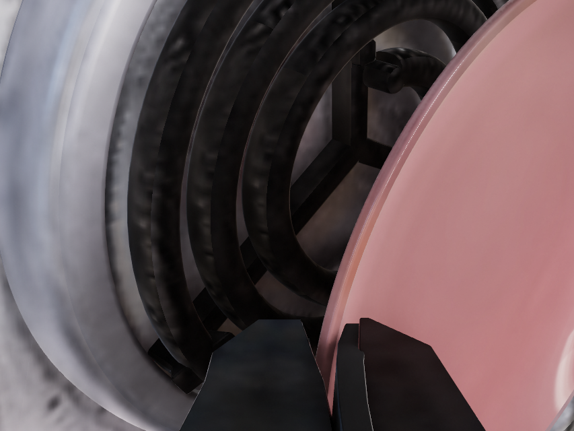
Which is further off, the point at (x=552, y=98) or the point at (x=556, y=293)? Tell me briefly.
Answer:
Probably the point at (x=556, y=293).
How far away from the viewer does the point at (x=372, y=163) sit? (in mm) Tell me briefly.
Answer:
The depth is 161 mm.
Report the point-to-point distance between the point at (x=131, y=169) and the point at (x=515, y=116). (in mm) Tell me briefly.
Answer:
The distance is about 59 mm.
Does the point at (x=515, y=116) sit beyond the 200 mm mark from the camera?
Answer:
no
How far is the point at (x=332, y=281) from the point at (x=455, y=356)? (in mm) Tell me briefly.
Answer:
About 27 mm apart.
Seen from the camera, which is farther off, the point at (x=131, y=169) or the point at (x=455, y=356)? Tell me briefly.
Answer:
The point at (x=455, y=356) is further.
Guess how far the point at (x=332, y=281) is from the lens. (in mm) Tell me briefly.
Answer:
The camera is 154 mm from the point at (x=332, y=281).
